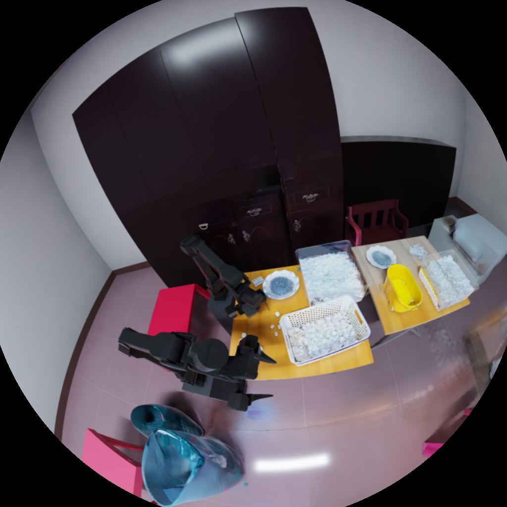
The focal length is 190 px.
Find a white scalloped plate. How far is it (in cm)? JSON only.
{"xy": [266, 284], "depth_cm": 95.1}
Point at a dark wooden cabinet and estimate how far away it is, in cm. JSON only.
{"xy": [257, 199], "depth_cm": 113.1}
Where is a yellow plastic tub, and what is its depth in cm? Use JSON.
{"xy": [397, 295], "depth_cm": 59.3}
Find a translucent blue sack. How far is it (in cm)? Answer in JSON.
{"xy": [224, 460], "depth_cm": 46.2}
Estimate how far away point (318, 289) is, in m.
0.758
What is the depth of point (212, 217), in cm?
122.1
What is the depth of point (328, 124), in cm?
78.0
